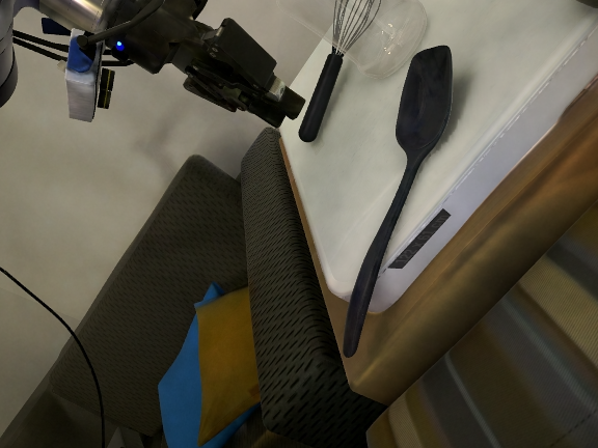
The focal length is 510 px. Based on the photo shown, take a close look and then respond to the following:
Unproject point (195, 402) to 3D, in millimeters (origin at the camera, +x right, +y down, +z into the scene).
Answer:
(-197, 341, 966)

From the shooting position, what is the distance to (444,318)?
15.03 inches

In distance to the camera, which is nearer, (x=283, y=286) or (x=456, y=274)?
(x=456, y=274)

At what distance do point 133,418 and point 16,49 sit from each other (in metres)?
0.863

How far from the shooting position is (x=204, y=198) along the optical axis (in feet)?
3.274

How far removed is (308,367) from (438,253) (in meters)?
0.201

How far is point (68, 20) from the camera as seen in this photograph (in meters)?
0.410

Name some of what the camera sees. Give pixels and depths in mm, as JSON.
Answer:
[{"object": "black whisk", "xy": [319, 111], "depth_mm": 638}, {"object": "dark spoon", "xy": [413, 136], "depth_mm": 416}]

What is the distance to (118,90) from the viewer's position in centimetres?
107.9

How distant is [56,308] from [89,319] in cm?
24.5

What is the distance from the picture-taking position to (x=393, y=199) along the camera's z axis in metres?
0.397

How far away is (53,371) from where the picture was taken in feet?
3.909

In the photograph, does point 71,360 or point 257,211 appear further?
point 71,360

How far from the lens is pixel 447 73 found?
397 millimetres

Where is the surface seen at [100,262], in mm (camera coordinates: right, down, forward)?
(-498, 97, 1268)

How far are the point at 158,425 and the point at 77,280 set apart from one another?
415mm

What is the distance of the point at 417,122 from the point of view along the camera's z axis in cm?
41.9

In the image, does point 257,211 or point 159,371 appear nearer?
point 257,211
